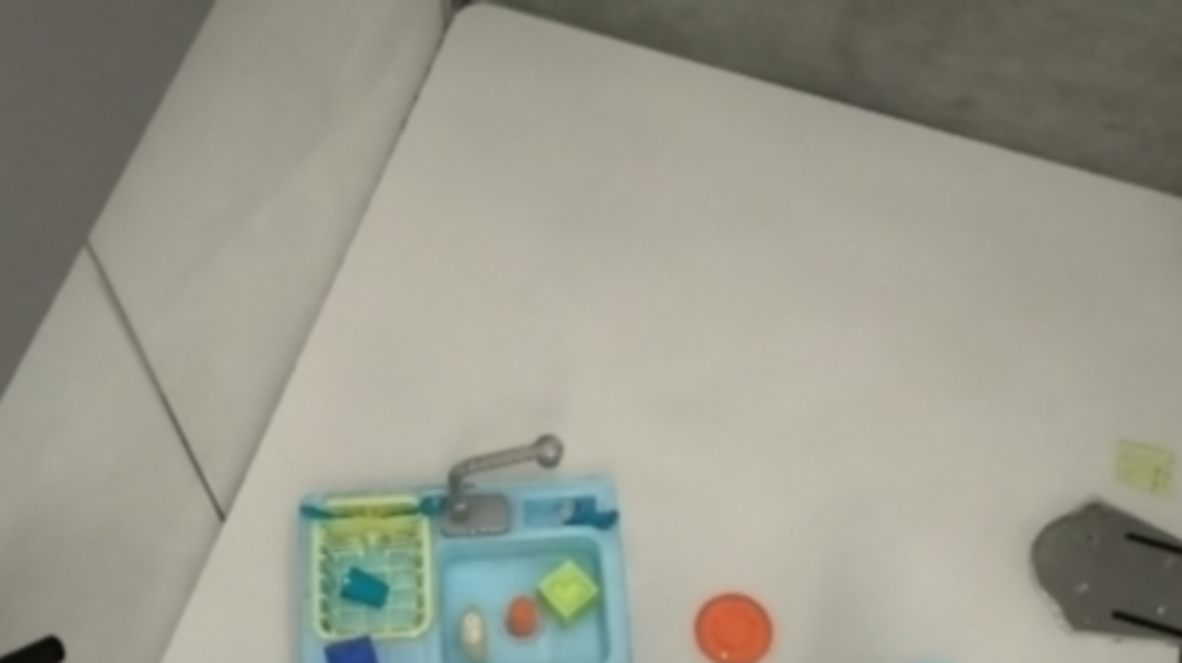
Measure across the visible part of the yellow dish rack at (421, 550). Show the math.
Physical size ≈ 14.1 cm
Opposite edges: (311, 568), (429, 568)
Size in pixels = 429 − 311 = 118 px
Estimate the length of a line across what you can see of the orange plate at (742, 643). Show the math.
Physical size ≈ 9.7 cm
Opposite edges: (695, 630), (772, 630)
Size in pixels = 772 − 695 = 77 px
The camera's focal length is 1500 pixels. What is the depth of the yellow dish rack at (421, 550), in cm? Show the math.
Depth = focal length × physical size / size in pixels = 1500 × 14.1 / 118 = 179.2 cm
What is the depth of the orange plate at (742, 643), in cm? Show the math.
Depth = focal length × physical size / size in pixels = 1500 × 9.7 / 77 = 189.0 cm
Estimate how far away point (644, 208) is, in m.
2.131
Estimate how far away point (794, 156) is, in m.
2.175
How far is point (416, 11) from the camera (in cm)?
206.8
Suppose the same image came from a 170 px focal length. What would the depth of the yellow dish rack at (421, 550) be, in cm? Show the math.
Depth = focal length × physical size / size in pixels = 170 × 14.1 / 118 = 20.3 cm
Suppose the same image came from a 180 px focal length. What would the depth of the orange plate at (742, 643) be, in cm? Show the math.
Depth = focal length × physical size / size in pixels = 180 × 9.7 / 77 = 22.7 cm
